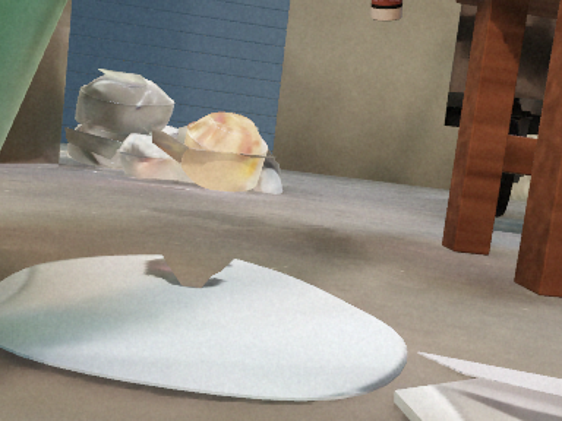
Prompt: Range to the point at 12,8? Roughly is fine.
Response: About 6 in.

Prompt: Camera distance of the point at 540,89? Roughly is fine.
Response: About 29 in.

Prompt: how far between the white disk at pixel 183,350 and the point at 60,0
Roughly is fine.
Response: About 5 in.

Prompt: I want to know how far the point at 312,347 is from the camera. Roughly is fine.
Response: About 8 in.

